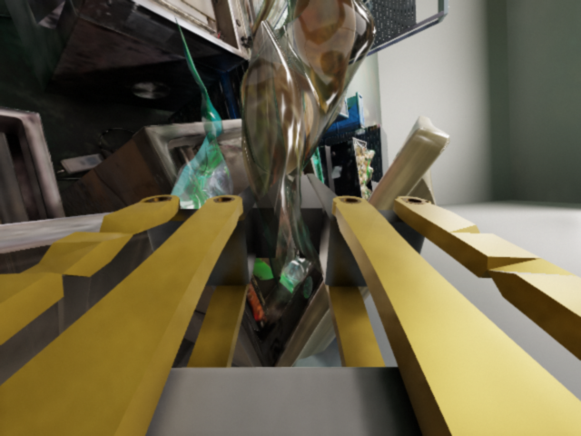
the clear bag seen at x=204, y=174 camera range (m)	0.334
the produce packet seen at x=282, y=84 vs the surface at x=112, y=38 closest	produce packet seen at x=282, y=84
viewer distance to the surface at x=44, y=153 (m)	0.325
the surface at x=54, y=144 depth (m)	0.757
